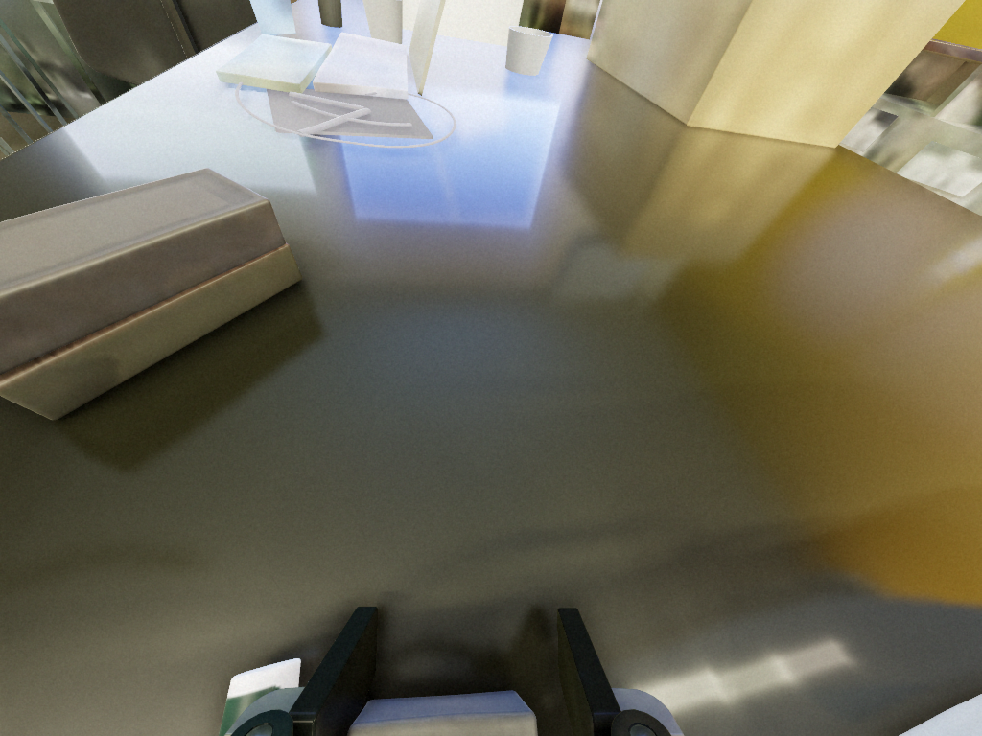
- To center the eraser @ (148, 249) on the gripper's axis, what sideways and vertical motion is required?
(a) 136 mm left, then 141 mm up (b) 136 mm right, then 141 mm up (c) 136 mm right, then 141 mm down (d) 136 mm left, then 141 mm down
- a
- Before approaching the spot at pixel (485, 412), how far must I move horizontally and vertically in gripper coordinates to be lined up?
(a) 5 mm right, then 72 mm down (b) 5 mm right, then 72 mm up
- b
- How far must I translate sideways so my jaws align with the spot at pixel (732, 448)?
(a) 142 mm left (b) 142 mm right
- b
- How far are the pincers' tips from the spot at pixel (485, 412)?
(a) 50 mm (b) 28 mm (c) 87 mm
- c
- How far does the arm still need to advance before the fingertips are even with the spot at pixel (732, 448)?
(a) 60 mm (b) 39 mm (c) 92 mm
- a
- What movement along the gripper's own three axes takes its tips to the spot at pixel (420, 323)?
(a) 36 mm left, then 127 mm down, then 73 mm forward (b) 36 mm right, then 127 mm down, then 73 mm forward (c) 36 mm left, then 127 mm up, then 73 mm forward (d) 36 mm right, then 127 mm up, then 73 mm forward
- c
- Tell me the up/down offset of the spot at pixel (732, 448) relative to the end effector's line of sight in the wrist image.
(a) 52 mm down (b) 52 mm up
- b
